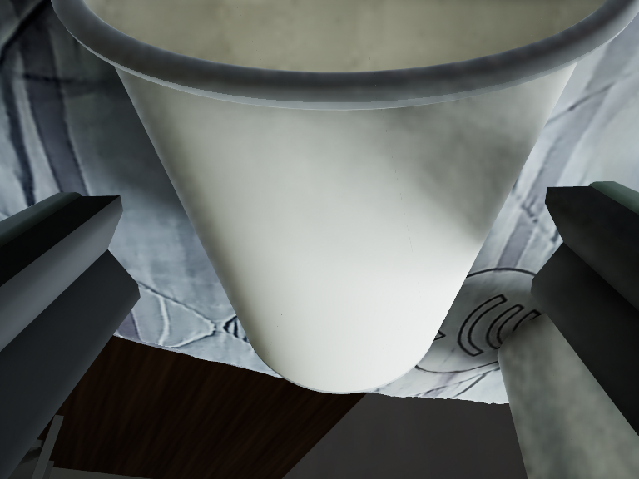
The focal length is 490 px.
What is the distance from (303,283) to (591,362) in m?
0.044

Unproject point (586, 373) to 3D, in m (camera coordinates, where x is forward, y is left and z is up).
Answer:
(0.152, -0.083, -0.042)

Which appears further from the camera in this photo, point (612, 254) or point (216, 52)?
point (216, 52)

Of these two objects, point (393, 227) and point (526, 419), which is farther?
point (526, 419)

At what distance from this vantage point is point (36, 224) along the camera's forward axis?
7.5 centimetres

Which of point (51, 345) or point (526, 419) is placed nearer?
point (51, 345)

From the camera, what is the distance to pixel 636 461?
0.129 metres

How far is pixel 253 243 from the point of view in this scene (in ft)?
0.217

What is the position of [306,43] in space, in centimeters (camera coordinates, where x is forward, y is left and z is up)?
(10.4, 0.3, 4.2)

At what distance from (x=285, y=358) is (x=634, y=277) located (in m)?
0.064

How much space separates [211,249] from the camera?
0.079m

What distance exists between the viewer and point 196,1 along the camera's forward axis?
0.087 metres

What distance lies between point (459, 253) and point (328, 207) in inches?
1.07

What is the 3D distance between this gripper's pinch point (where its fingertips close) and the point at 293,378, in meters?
0.037

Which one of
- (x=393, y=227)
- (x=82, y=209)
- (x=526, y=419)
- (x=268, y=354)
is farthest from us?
(x=526, y=419)

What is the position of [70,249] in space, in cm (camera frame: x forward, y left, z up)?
(7.2, 3.7, -0.1)

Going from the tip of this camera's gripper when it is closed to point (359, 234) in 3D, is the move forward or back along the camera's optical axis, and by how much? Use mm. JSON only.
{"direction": "back", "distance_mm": 45}

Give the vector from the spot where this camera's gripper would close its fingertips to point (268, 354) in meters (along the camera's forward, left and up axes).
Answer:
(0.001, 0.014, -0.029)

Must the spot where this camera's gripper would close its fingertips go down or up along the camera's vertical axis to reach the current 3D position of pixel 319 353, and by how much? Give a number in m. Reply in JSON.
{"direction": "down", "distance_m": 0.026}

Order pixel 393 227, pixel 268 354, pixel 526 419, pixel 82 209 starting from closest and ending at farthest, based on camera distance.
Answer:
pixel 393 227
pixel 82 209
pixel 268 354
pixel 526 419

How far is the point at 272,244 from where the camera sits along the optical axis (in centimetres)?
6.4

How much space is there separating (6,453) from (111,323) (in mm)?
29

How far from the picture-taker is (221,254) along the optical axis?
0.250 feet

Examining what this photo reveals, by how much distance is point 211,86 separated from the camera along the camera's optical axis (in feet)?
0.134

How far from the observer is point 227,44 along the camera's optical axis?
0.315 feet

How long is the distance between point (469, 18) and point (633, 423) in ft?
0.234

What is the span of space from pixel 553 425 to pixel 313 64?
12.8cm
